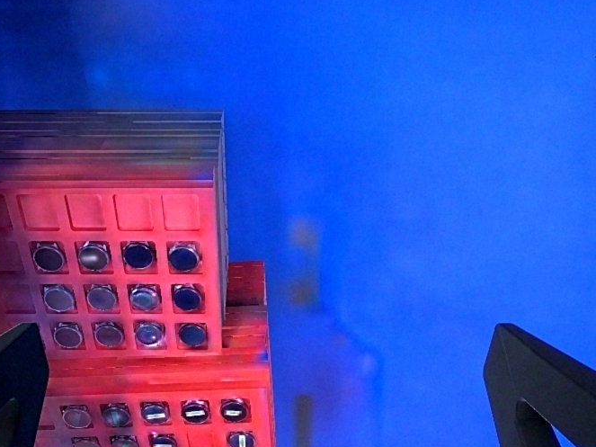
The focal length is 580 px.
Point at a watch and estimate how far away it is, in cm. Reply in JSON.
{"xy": [98, 295], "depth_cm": 91.2}
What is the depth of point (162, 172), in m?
0.85
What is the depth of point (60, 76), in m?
1.02
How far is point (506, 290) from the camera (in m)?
1.27
